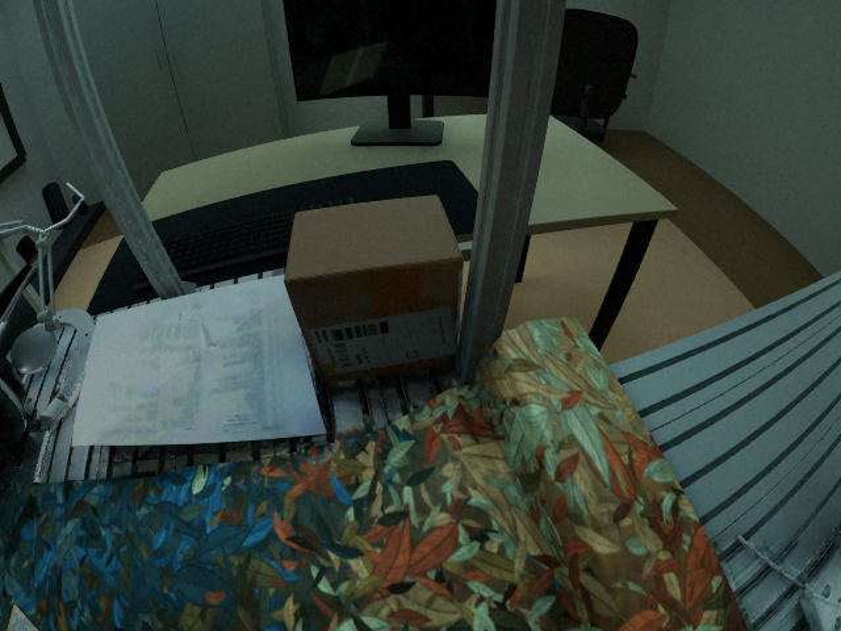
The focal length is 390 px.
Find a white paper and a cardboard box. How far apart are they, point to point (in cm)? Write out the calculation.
White paper: pixel (209, 370), depth ≈ 36.0 cm
Cardboard box: pixel (368, 305), depth ≈ 33.0 cm
Gap in the image plane ≈ 18.8 cm
Depth gap = 36.0 − 33.0 = 3.0 cm
Total distance = √(gap in the image plane² + depth gap²) = √(18.8² + 3.0²) = 19.0 cm
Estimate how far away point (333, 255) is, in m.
0.315
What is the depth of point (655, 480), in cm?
24.7
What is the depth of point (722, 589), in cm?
17.7
